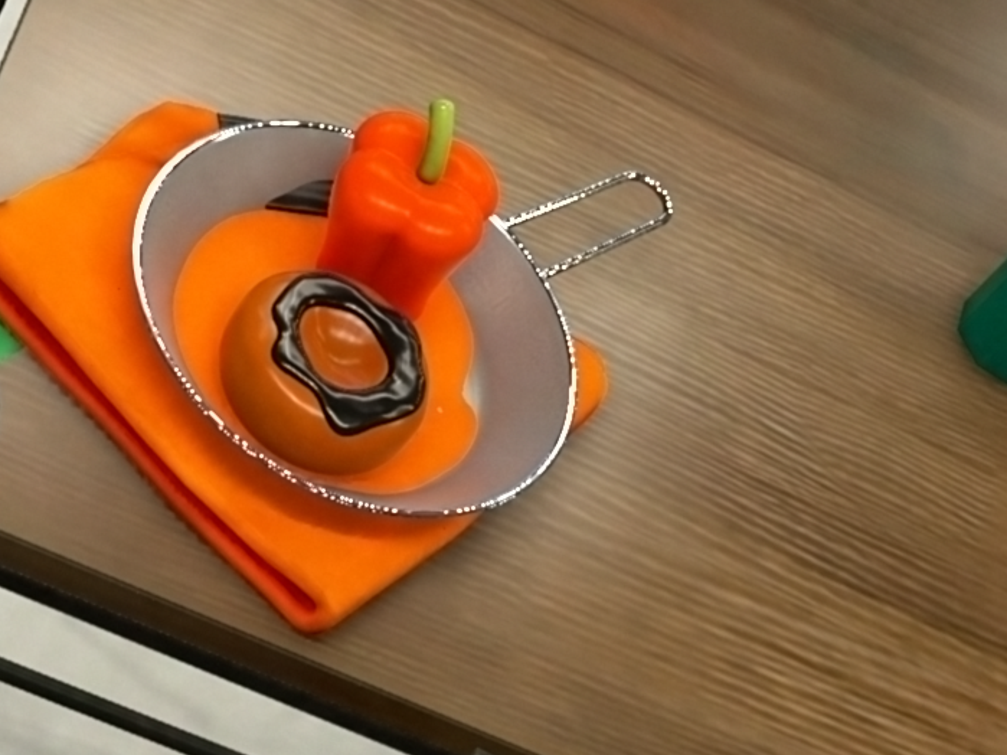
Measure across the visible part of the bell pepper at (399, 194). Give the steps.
True size ≈ 4.4 cm
Edges: (342, 163), (481, 239)
Size in the image = sqrt((481 - 342)^2 + (239 - 163)^2) = 158 px
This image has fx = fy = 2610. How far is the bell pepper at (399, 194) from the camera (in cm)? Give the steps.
Depth = focal length * true size / size in the image = 2610 * 4.4 / 158 = 72.7 cm
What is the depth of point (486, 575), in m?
0.757
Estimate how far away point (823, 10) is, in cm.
99.2
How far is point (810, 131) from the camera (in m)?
0.947
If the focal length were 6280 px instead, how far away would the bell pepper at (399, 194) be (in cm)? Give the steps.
Depth = focal length * true size / size in the image = 6280 * 4.4 / 158 = 174.9 cm
